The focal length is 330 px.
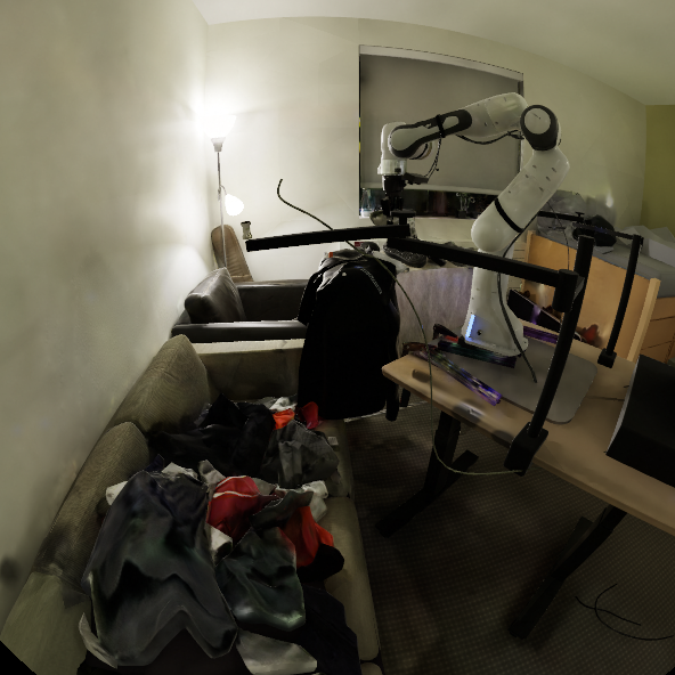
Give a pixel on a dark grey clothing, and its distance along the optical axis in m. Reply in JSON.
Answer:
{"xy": [306, 449], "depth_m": 1.060}

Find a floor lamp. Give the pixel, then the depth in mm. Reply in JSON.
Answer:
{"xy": [212, 127], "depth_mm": 1797}

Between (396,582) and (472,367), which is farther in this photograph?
(396,582)

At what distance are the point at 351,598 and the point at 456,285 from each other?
1.227m

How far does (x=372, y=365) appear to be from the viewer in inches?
49.85

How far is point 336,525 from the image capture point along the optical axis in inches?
36.16

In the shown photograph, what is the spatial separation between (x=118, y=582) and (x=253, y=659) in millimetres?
280

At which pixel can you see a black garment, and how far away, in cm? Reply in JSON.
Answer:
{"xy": [358, 355], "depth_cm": 122.8}

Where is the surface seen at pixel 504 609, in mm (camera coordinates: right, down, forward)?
(628, 1091, 888)

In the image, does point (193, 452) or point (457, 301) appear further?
point (457, 301)

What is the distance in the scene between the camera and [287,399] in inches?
52.14

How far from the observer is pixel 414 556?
1.185 metres

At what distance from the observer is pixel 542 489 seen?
4.552ft

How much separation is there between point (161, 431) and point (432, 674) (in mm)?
1259

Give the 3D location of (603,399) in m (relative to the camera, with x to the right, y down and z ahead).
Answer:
(0.740, 0.194, 0.715)

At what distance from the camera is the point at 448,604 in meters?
0.961

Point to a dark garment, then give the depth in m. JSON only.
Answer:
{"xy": [261, 558], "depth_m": 0.634}

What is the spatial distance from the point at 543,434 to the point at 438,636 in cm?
92.8

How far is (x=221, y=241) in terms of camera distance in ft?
7.716

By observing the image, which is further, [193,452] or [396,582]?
[396,582]

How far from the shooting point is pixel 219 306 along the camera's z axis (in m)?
1.848
